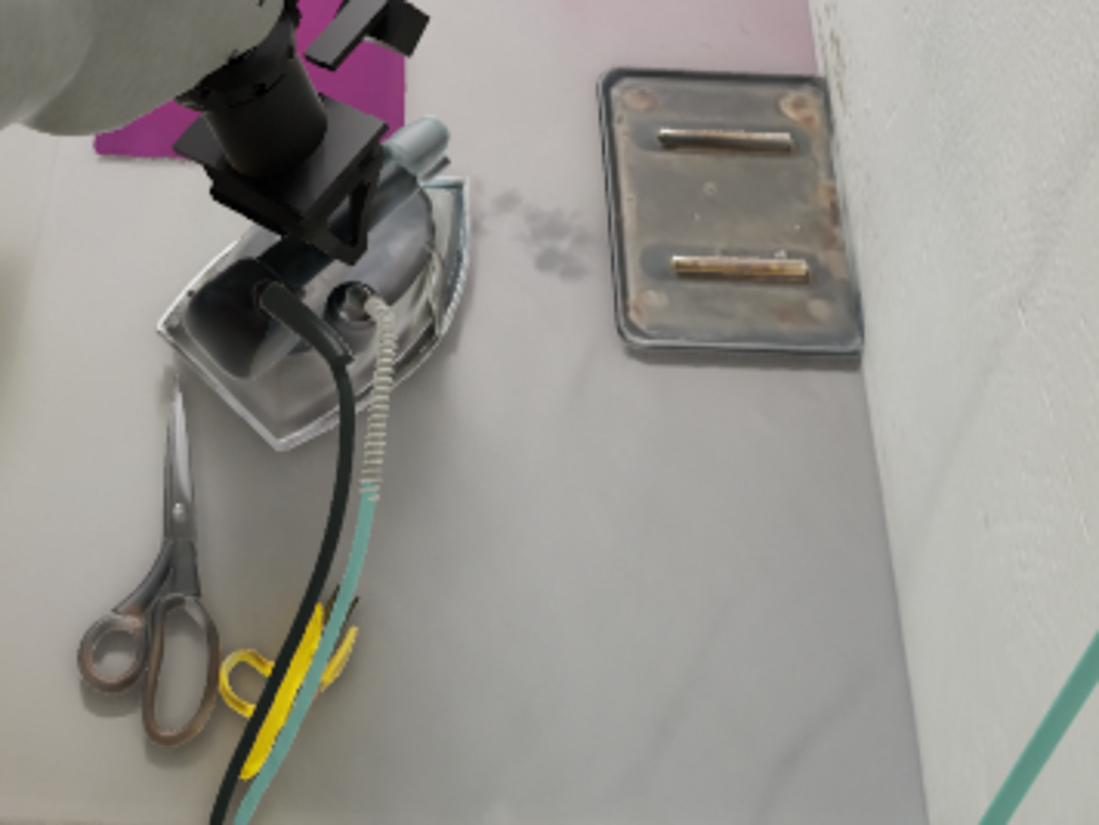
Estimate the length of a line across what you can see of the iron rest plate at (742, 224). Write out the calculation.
Actual span: about 15.6 cm
Opposite edges: (608, 222), (839, 203)
Span in pixels = sqrt((839 - 608)^2 + (222 - 203)^2) = 232 px
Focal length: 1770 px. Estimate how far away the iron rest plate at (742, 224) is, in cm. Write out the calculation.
Distance = focal length * actual span / span in pixels = 1770 * 15.6 / 232 = 119.0 cm
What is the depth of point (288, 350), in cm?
100.5
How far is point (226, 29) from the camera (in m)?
0.787
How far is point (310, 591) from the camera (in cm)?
89.4
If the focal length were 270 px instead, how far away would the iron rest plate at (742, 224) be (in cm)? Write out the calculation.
Distance = focal length * actual span / span in pixels = 270 * 15.6 / 232 = 18.2 cm
